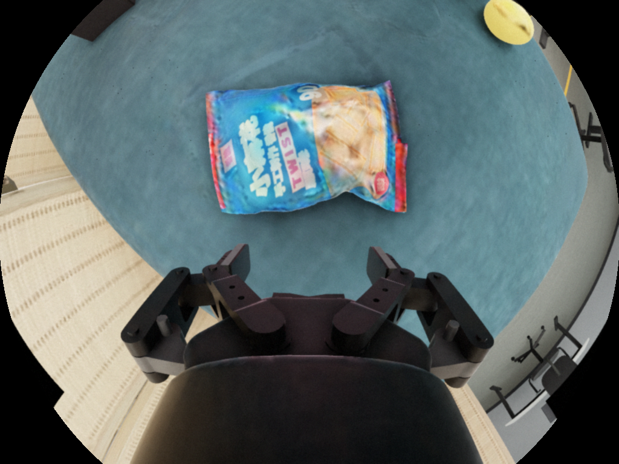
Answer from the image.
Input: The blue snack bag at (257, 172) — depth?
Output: ~15.8 cm
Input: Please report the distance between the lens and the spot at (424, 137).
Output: ~18.0 cm
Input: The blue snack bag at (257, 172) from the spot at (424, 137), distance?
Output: ~16.4 cm
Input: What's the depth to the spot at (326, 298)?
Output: ~8.7 cm
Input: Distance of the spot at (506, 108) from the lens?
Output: ~15.8 cm
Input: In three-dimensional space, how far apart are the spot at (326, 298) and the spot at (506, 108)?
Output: ~31.9 cm
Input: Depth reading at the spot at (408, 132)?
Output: ~17.9 cm
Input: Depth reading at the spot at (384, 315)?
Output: ~6.6 cm
